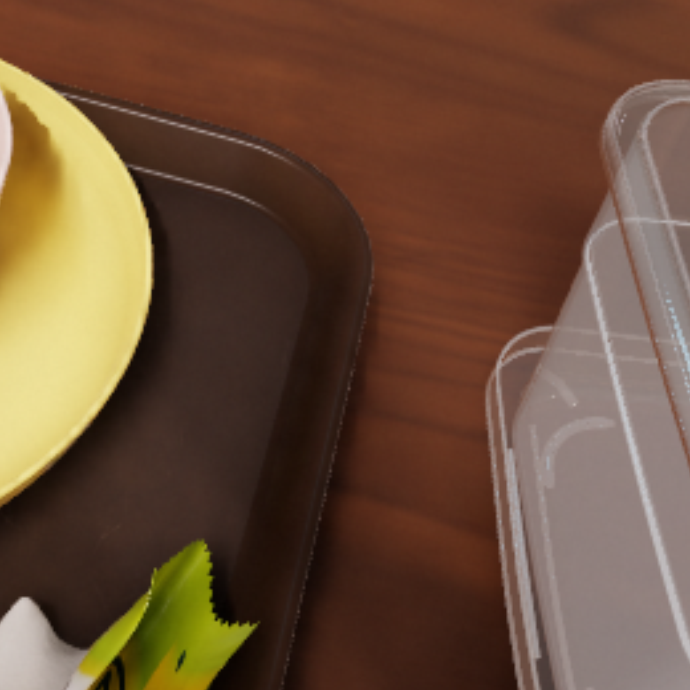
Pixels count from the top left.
I'd like the distance from the camera to pixel (484, 335). Give it in centimetres. Answer: 33.4
how far away is pixel (242, 391) from the camera in this shot
Give it in centimetres. Answer: 29.9
Determine whether pixel (521, 96) or pixel (386, 380) is closer to the camera. Answer: pixel (386, 380)
depth of pixel (173, 59)
Give it in centimetres. Answer: 38.8
What distance is pixel (309, 356) from the camera at? Give it in centimetres. Answer: 30.6
Please determine how far apart pixel (173, 59) and pixel (309, 356) are. Give it in centimetres. Answer: 14.0
